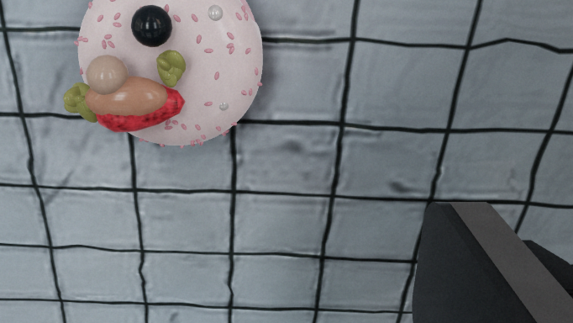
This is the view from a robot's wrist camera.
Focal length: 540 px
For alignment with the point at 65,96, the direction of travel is left.
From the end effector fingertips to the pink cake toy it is 11.0 cm.
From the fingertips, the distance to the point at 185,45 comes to 11.2 cm.
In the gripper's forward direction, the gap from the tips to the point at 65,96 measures 10.3 cm.
